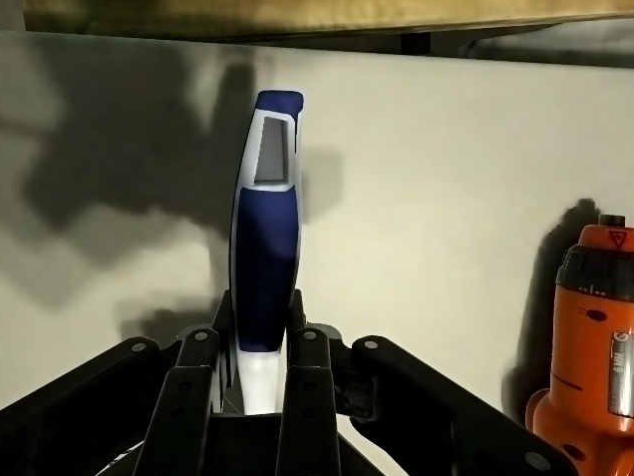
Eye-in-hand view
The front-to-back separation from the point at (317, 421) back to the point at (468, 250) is 17 cm.
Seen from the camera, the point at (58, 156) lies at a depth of 21 cm.
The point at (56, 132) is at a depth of 21 cm.
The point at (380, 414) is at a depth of 12 cm.
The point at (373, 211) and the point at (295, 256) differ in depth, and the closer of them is the point at (295, 256).
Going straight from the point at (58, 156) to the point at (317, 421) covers 22 cm.
